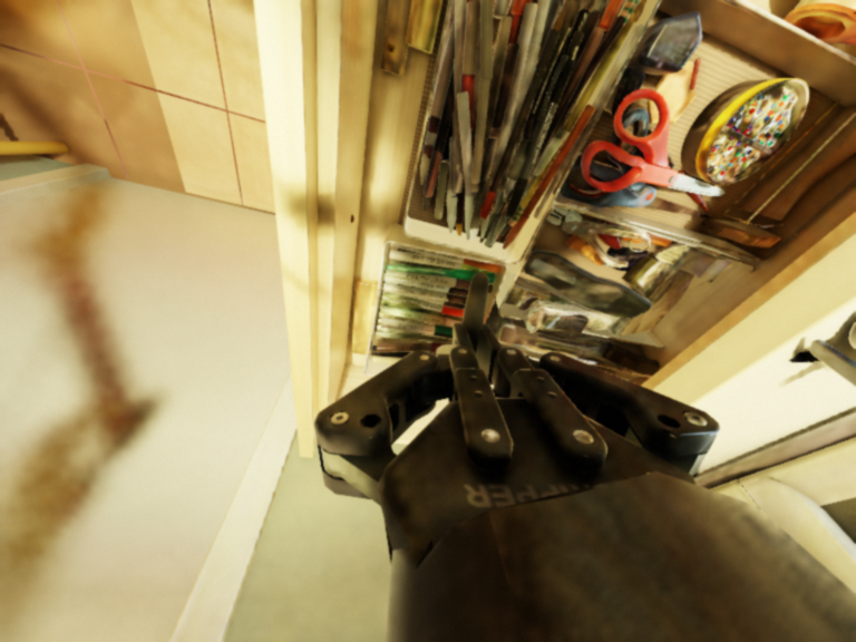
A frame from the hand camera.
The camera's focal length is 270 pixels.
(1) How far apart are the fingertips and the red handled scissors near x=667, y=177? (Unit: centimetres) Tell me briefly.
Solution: The gap is 29.8 centimeters.
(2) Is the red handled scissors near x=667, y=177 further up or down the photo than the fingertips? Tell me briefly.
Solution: In the photo, the red handled scissors near x=667, y=177 appears further up.
